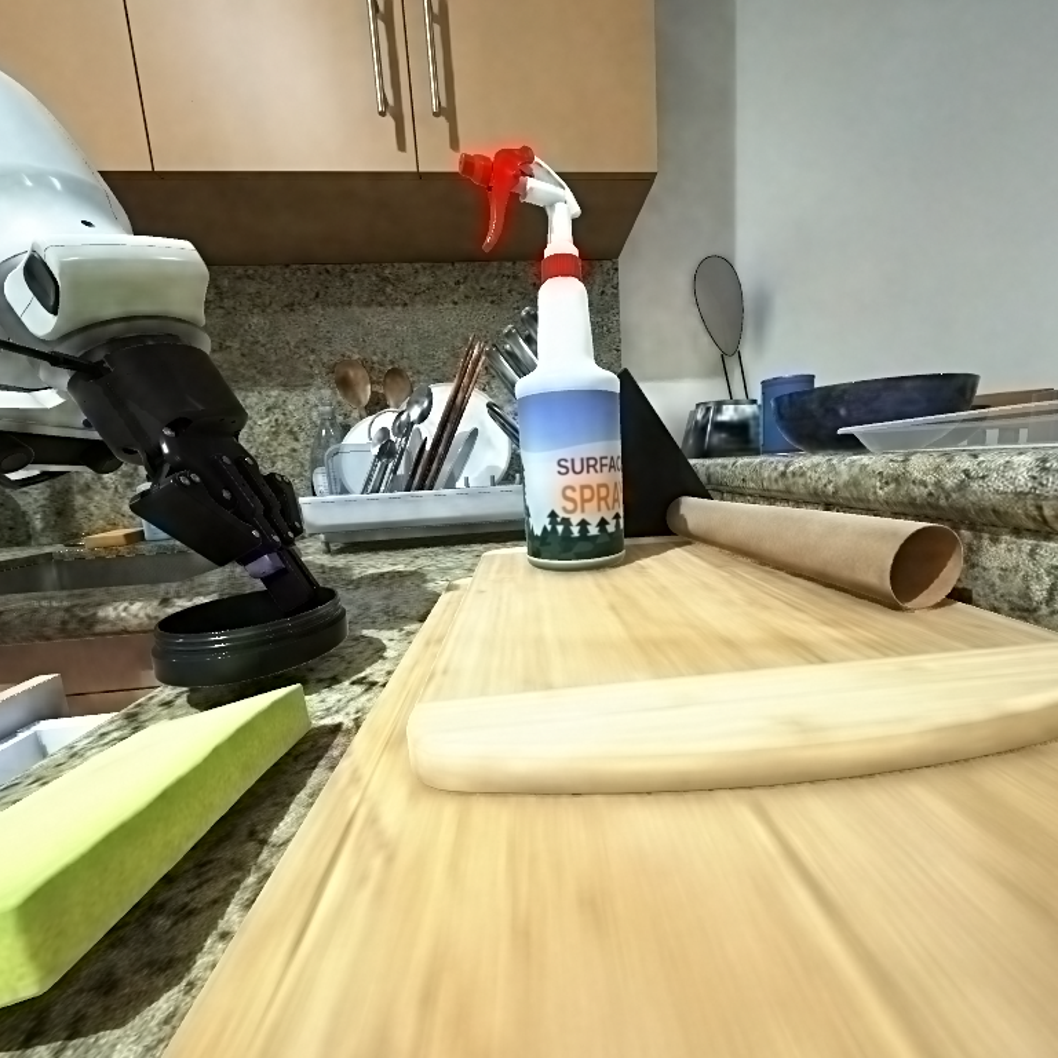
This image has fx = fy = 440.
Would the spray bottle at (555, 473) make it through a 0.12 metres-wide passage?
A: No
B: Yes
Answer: B
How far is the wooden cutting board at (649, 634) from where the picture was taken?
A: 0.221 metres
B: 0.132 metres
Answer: A
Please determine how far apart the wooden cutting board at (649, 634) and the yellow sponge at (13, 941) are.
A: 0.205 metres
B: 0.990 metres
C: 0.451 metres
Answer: A
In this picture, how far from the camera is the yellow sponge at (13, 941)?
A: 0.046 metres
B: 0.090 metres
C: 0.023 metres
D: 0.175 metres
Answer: B
